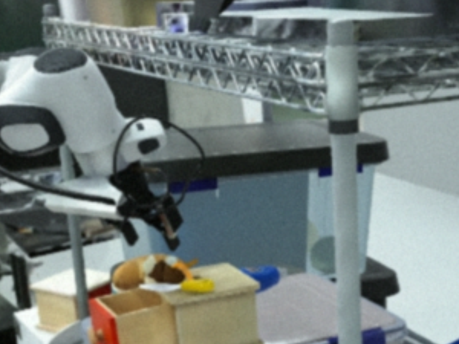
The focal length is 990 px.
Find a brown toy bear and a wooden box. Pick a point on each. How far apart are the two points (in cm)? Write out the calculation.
Brown toy bear: pixel (173, 277), depth ≈ 157.4 cm
Wooden box: pixel (225, 326), depth ≈ 157.4 cm
Offset across the image ≈ 11.3 cm
Depth offset = 157.4 − 157.4 = 0.0 cm
Distance = √(offset across the image² + depth offset²) = √(11.3² + 0.0²) = 11.3 cm
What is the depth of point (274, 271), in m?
1.89
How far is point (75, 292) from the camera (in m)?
2.36
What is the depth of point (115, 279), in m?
1.73
